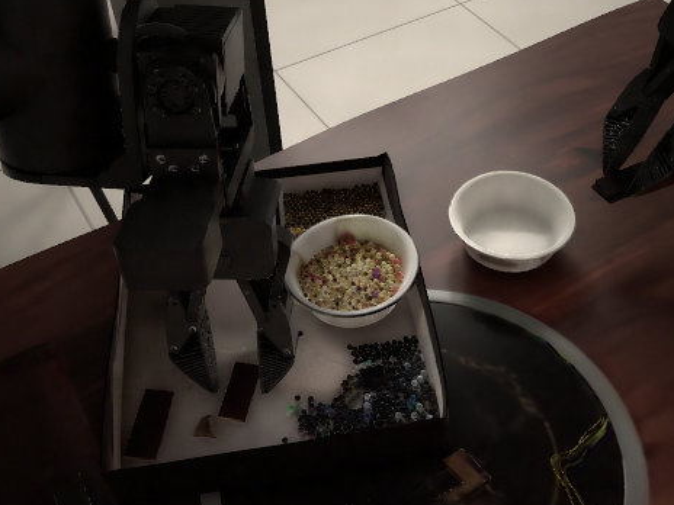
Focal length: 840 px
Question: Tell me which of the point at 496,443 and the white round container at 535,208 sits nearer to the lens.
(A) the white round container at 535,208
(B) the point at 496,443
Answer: B

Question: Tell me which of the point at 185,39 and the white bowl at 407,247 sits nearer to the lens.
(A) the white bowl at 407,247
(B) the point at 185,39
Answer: B

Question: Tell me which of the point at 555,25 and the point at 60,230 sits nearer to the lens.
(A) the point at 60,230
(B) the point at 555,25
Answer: A

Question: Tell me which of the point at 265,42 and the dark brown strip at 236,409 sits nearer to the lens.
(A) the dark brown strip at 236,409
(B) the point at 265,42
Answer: A

